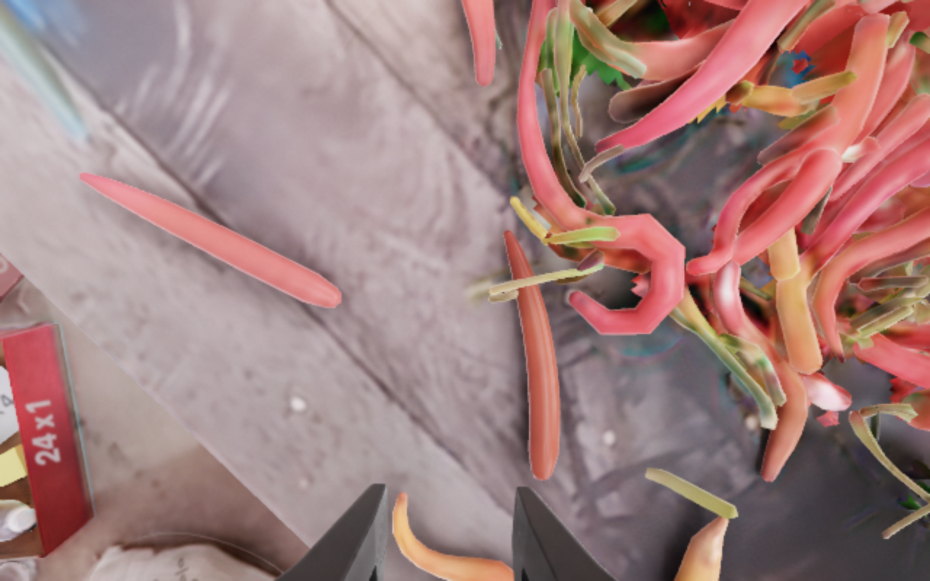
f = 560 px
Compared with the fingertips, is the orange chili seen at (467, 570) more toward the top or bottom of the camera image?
Bottom.

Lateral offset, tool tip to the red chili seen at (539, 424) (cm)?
Right 2.3 cm.

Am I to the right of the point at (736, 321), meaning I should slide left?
No.

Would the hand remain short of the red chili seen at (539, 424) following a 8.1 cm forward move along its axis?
No.

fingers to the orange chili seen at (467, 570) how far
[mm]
55 mm.

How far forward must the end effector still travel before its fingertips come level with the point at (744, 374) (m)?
0.039 m.

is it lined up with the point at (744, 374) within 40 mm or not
No.

